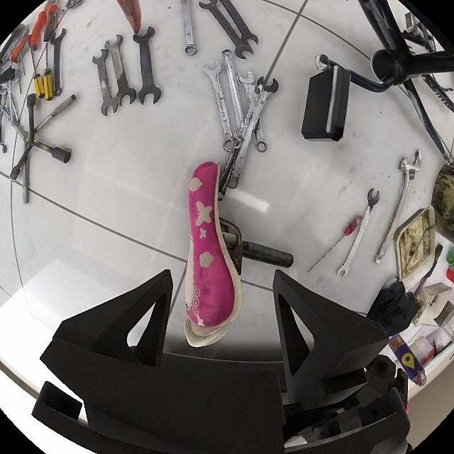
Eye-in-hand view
Operator: Would a move to the left bring the gripper in line with the black rag at (x=393, y=306)?
Robot: No.
Operator: Should the jaws be shifted right to match up with the surface at (x=382, y=318)?
Robot: Yes.
Operator: How far is the silver adjustable wrench at (x=408, y=179) from where the fingertips are? Answer in cm. A rough figure will do.
Robot: 35 centimeters.
Operator: How far left/right must the TCP travel to sit in line with the silver spanner at (x=191, y=37)? Answer in cm. A rough figure will do.
Robot: Left by 4 centimeters.
